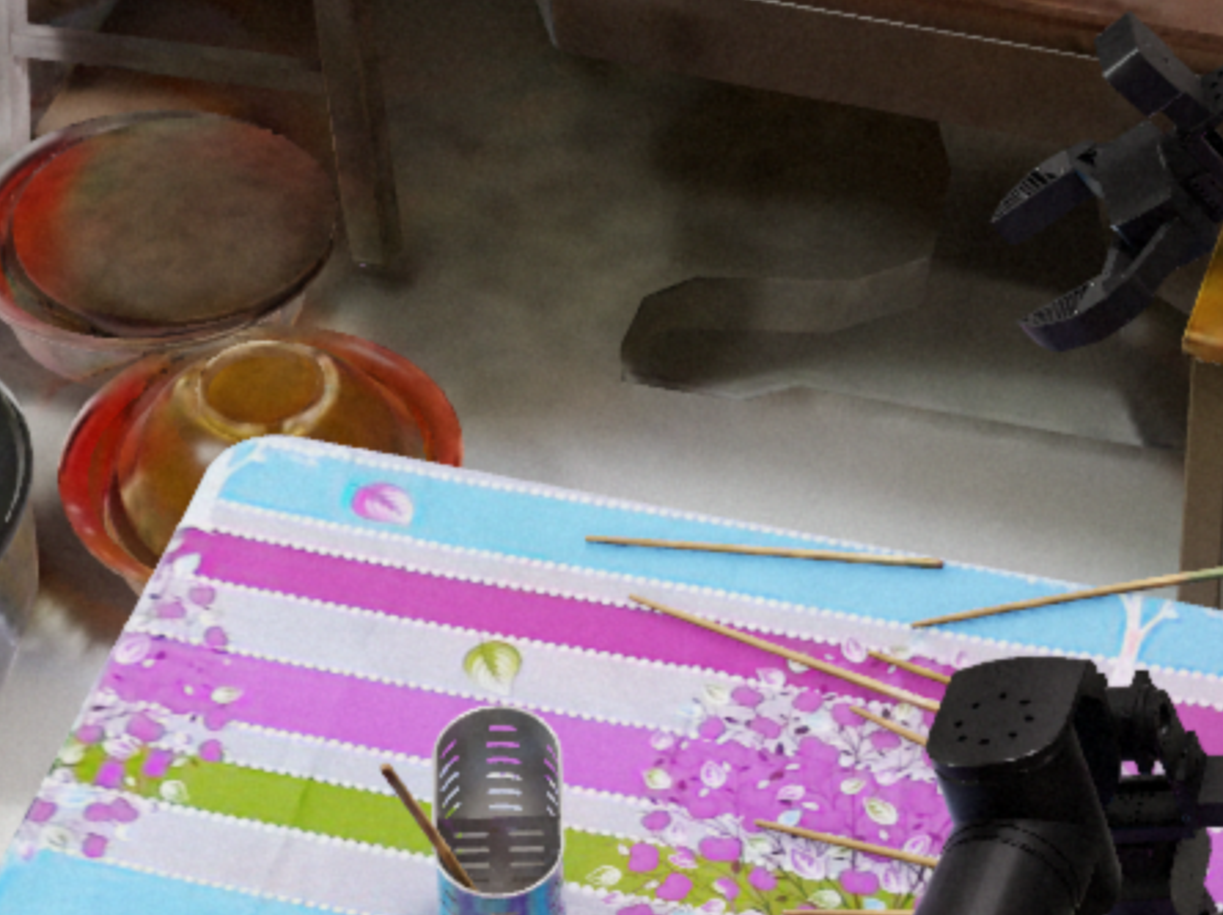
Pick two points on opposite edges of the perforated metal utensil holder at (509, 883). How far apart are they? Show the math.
Real size ≈ 7.2 cm
Edge pixels: (437, 882), (562, 878)
Size in the image = sqrt((562 - 437)^2 + (882 - 878)^2) = 125 px
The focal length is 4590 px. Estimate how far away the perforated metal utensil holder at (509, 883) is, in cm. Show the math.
Distance = focal length * real size / size in the image = 4590 * 7.2 / 125 = 264.4 cm
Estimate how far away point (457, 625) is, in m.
2.952
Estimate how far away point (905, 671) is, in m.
2.895
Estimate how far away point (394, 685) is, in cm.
291.5
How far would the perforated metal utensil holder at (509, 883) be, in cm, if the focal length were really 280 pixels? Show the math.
Distance = focal length * real size / size in the image = 280 * 7.2 / 125 = 16.1 cm
